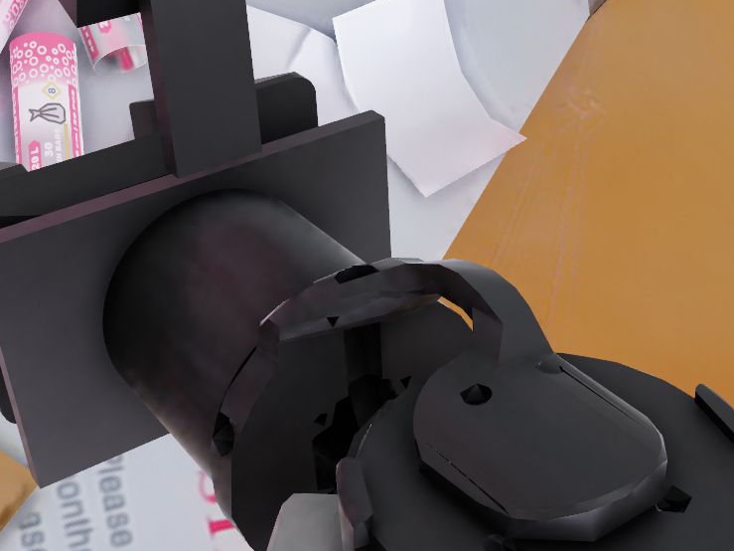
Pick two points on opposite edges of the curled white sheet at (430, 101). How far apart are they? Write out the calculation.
Actual size ≈ 10.4 cm
Opposite edges: (375, 0), (468, 172)
Size in pixels = √((468 - 375)² + (172 - 0)²) = 196 px
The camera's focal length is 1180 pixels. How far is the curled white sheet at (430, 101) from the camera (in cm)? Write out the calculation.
Depth = focal length · actual size / size in pixels = 1180 · 10.4 / 196 = 62.6 cm
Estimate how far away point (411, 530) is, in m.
0.174
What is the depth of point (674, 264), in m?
0.874
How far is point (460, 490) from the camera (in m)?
0.175
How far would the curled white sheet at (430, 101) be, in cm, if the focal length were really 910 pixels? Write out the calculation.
Depth = focal length · actual size / size in pixels = 910 · 10.4 / 196 = 48.3 cm
